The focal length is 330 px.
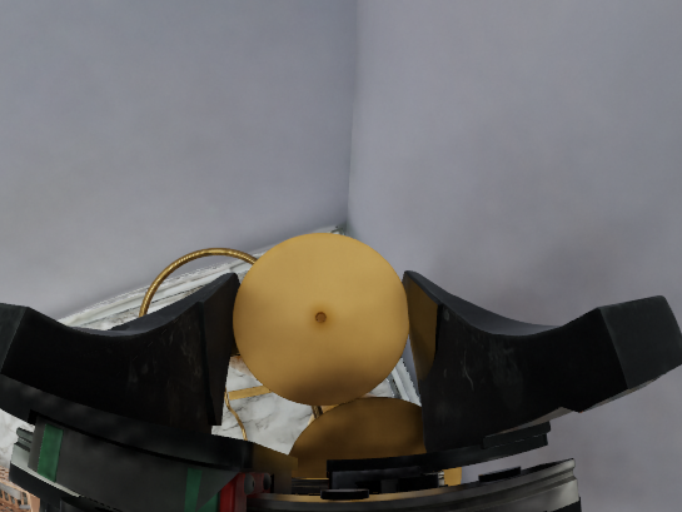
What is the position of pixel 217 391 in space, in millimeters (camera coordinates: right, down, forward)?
(-48, 53, 115)

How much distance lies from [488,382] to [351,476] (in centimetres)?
3.9

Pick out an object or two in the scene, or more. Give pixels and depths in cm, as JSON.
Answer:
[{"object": "yellow wine glass", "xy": [341, 297], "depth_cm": 14.3}, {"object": "gold wine glass rack", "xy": [229, 253], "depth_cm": 16.4}]

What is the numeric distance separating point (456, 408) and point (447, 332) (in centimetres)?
2.4

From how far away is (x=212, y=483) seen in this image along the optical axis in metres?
0.025

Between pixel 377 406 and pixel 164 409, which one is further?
pixel 377 406

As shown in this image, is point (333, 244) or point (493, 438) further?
point (333, 244)

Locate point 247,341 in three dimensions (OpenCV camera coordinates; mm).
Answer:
(-39, 36, 132)

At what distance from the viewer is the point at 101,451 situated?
25mm

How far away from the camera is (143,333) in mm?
70

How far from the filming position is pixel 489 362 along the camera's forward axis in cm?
7.0

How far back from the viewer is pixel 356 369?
0.130 meters

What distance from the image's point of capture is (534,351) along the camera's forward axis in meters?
0.052

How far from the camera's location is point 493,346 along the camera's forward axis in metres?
0.069

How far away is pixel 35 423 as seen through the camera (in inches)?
0.97

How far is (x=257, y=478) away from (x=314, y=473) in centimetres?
10.5

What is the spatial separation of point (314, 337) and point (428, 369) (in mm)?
50

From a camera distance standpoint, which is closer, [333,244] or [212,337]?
[212,337]
